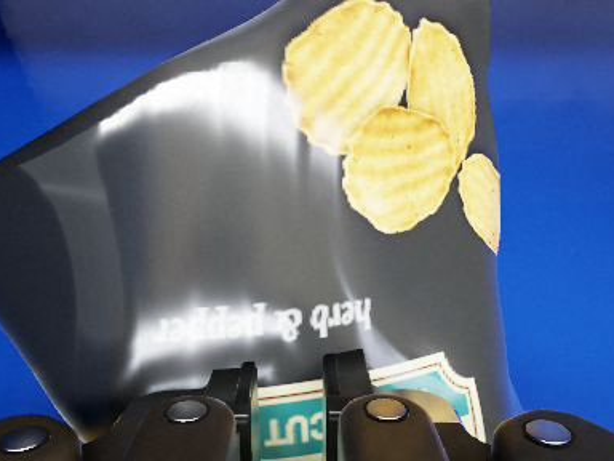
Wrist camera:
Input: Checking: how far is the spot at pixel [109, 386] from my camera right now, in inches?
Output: The spot at pixel [109, 386] sits about 4 inches away.
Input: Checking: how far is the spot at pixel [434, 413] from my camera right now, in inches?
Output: The spot at pixel [434, 413] sits about 3 inches away.
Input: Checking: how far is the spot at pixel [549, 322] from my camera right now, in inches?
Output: The spot at pixel [549, 322] sits about 8 inches away.
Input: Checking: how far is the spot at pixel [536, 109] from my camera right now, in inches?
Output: The spot at pixel [536, 109] sits about 11 inches away.
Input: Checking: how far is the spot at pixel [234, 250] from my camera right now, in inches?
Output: The spot at pixel [234, 250] sits about 4 inches away.
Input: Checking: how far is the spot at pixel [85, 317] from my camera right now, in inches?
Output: The spot at pixel [85, 317] sits about 4 inches away.
